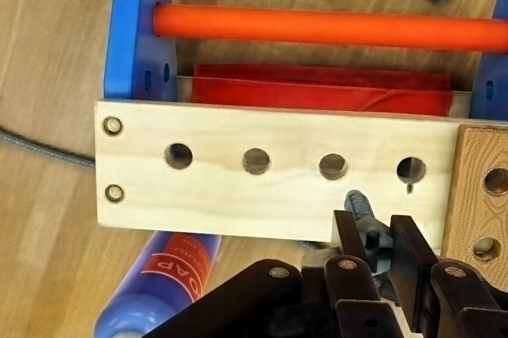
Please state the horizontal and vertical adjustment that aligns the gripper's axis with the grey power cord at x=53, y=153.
The in-plane displacement from the gripper axis to the grey power cord at x=53, y=153 amounts to 218 mm to the left and 24 mm down.
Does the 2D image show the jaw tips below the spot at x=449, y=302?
No.
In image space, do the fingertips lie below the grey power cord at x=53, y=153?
Yes.
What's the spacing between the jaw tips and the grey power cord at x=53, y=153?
That's about 289 mm.
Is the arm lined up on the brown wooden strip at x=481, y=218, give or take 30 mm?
no
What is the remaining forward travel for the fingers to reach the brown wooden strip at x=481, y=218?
61 mm more.
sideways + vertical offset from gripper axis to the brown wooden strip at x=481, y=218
Move 66 mm to the right and 18 mm down.
